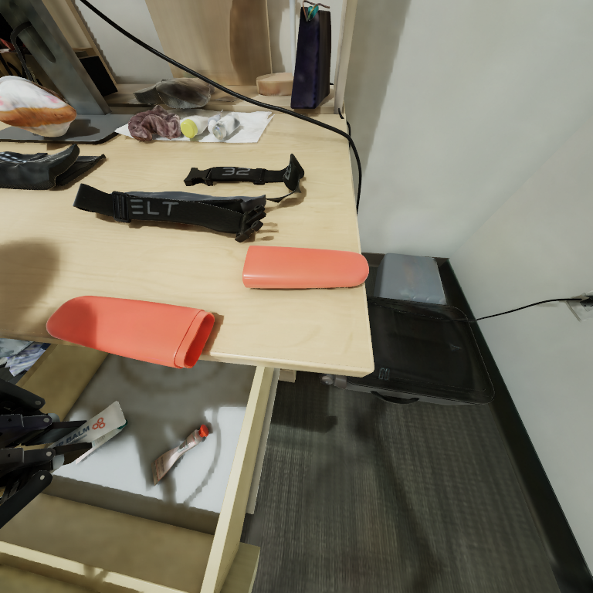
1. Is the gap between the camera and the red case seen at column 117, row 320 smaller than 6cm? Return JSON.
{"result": false}
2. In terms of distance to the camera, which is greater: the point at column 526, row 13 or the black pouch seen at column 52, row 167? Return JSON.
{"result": "point at column 526, row 13"}
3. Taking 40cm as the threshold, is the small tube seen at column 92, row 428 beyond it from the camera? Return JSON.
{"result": false}
